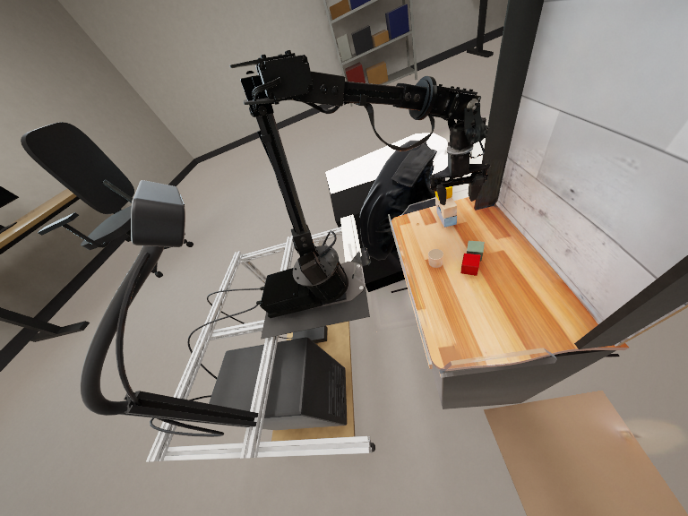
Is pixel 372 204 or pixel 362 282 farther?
pixel 372 204

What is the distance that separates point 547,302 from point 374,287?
763mm

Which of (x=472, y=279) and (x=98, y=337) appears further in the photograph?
(x=472, y=279)

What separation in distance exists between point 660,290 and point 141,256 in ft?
1.423

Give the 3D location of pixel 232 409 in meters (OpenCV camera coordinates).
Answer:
(-0.177, 0.241, 0.341)

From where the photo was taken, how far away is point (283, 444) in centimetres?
36.4

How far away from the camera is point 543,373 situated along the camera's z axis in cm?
39.2

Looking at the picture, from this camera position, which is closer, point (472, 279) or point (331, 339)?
point (472, 279)

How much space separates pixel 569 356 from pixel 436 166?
0.665 meters

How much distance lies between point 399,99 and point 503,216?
14.79 inches

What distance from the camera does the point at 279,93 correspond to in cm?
21.3

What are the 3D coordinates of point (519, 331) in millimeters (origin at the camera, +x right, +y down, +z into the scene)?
(280, 118, 343)

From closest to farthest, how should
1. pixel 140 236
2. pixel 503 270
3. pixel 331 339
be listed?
pixel 140 236, pixel 503 270, pixel 331 339

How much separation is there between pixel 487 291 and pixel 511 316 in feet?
0.180

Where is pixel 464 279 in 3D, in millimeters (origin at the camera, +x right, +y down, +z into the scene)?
(240, 42, 428)

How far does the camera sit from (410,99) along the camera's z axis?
28.6 centimetres

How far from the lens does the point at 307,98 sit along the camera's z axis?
0.251m

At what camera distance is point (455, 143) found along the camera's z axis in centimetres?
36.3

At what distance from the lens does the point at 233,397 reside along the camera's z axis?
1.635ft

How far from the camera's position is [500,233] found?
467mm

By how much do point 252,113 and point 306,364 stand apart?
48.4cm

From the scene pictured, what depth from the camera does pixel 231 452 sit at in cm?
38.7

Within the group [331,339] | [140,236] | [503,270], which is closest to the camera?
[140,236]
